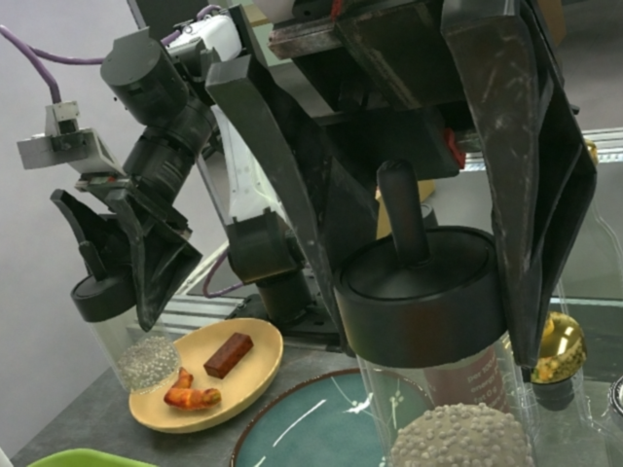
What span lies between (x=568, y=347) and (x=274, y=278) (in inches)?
22.60

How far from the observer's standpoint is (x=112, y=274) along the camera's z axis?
2.012ft

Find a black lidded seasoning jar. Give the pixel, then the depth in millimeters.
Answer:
(153, 368), 620 millimeters

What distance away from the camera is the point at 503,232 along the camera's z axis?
22.3cm

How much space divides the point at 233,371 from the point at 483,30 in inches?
28.73

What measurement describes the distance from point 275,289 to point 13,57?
0.474 meters

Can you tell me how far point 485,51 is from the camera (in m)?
0.194

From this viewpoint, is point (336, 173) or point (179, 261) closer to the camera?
point (336, 173)

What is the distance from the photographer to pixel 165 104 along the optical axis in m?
0.611

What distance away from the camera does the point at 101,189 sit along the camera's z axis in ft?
1.933

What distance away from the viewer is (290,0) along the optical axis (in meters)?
0.232

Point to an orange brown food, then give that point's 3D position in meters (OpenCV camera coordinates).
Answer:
[185, 402], at (-0.147, 0.197, 0.810)

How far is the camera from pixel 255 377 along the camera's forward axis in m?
0.839

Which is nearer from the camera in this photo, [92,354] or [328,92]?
[328,92]

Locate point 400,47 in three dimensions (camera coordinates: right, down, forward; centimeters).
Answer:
(2.8, -5.9, 21.9)

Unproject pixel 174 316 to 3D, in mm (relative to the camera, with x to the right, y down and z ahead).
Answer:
(-208, 126, 1053)

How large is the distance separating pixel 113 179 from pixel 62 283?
456mm

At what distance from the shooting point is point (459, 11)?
18.9cm
